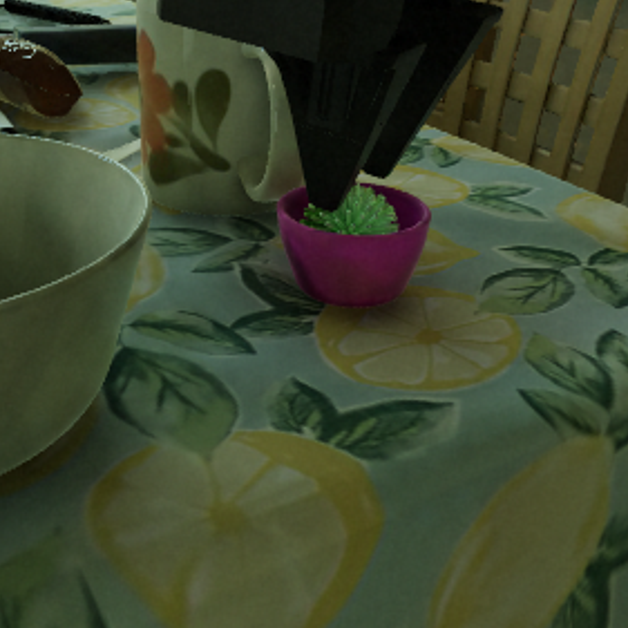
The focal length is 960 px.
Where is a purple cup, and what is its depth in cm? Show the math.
Pixel: (347, 280)
Endpoints: (284, 245), (424, 245)
Apparent span = 424 − 284 = 140 px
True span ≈ 5.2 cm
Distance = focal length × true span ÷ apparent span = 960 × 5.2 ÷ 140 = 35.7 cm
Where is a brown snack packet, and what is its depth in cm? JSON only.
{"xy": [25, 77], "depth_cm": 55.0}
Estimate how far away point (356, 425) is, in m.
0.292
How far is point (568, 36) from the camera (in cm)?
92.4
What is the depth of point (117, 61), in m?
0.674
